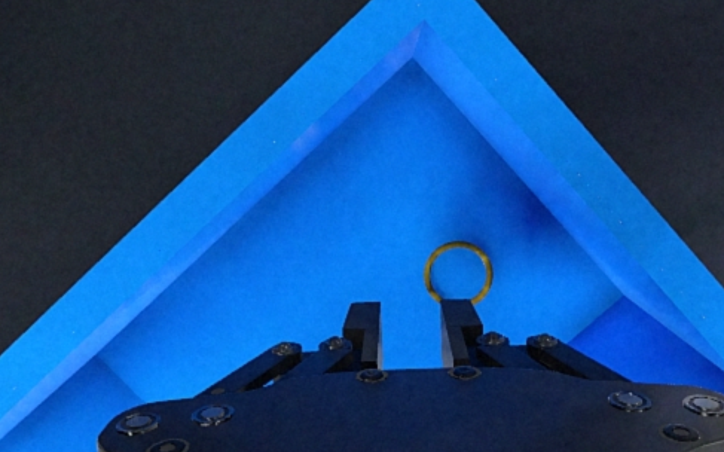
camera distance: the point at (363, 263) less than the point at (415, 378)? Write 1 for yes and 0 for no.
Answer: 0
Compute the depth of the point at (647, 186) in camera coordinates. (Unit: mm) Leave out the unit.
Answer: 197
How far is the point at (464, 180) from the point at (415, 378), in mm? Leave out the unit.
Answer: 99
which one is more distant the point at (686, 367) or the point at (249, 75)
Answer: point at (249, 75)
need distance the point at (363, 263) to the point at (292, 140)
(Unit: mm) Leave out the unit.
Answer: 84
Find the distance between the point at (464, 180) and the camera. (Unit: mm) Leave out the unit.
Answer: 196
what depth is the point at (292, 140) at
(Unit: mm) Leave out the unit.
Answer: 123
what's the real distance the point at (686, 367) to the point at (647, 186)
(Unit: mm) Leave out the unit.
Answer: 67
